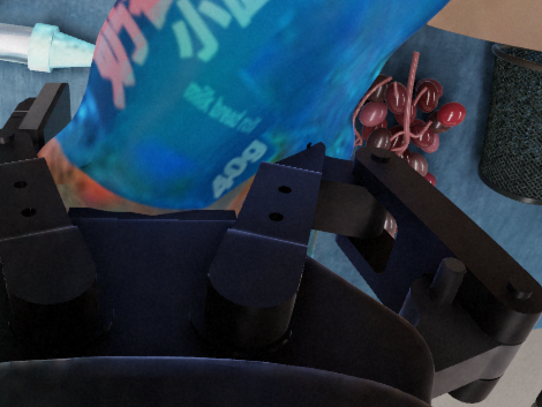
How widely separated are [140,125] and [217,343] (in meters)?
0.04

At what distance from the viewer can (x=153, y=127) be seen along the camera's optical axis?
0.08 meters

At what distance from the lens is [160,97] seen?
83mm

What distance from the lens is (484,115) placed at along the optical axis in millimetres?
387

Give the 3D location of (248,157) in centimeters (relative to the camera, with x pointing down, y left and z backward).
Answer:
(-0.9, 0.4, -10.1)

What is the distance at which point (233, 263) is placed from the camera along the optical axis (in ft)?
0.22

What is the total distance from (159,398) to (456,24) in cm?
13.6

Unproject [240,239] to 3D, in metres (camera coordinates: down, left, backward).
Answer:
(0.005, 0.004, -0.072)

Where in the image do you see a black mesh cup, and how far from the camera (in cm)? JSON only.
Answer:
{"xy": [511, 189], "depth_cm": 35.5}

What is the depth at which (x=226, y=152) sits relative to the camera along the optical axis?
94 mm

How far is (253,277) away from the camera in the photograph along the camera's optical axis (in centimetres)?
6.5

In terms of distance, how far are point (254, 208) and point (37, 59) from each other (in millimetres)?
247

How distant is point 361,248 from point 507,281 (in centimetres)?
4.2

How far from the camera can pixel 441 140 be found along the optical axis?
38.7 cm

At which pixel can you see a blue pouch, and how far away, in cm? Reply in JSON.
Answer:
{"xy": [243, 70], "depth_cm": 8.4}

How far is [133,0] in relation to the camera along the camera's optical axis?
0.08 metres

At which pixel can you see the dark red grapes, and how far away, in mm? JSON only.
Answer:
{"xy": [374, 129], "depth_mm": 352}
